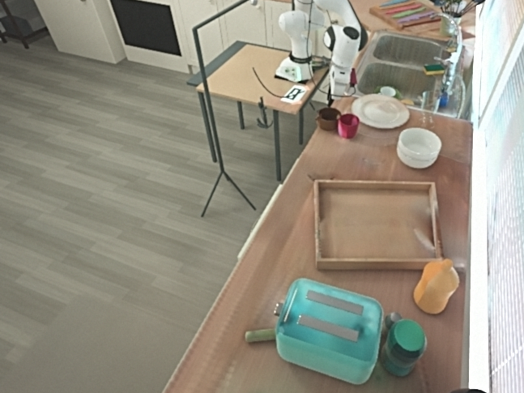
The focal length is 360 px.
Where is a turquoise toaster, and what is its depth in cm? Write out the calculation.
Pixel: (327, 322)
Edge pixels: (274, 311), (378, 346)
Apparent span = sqrt((378 - 274)**2 + (346 - 311)**2) = 110 px
Actual span ~ 25.5 cm
Depth = focal length * actual span / apparent span = 360 * 25.5 / 110 = 83.5 cm
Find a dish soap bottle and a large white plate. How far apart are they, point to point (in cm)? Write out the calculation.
Dish soap bottle: at (448, 78), depth ~ 164.9 cm
Large white plate: at (381, 108), depth ~ 170.2 cm
Gap in the image plane ~ 32.4 cm
Depth gap = 170.2 - 164.9 = 5.3 cm
Total distance = sqrt(gap in the image plane**2 + depth gap**2) = sqrt(32.4**2 + 5.3**2) = 32.8 cm
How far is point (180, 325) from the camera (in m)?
1.82
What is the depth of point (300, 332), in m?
0.79
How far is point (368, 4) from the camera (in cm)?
273.4
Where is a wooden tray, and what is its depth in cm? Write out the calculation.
Pixel: (404, 209)
Edge pixels: (315, 224), (439, 224)
Apparent span = 439 - 315 = 124 px
Actual span ~ 40.4 cm
Depth = focal length * actual span / apparent span = 360 * 40.4 / 124 = 117.3 cm
